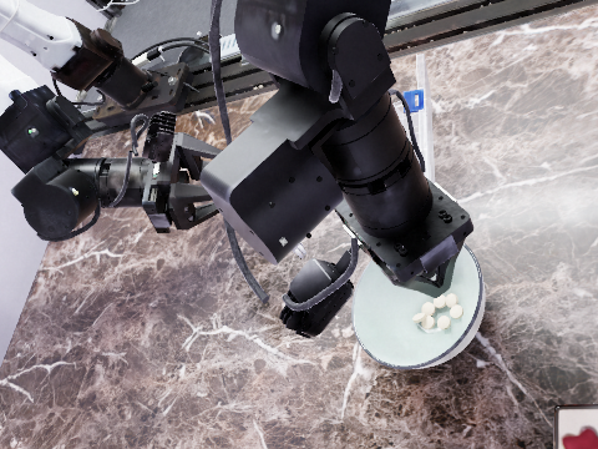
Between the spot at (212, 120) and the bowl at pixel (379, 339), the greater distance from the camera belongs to the spot at (212, 120).
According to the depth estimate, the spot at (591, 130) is 61.7 cm from the camera.
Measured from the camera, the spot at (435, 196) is 49.6 cm away.
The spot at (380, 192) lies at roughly 45.6 cm from the camera.
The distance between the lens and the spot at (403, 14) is 83.7 cm.
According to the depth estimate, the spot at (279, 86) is 44.8 cm from the camera.
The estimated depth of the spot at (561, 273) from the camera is 57.5 cm.
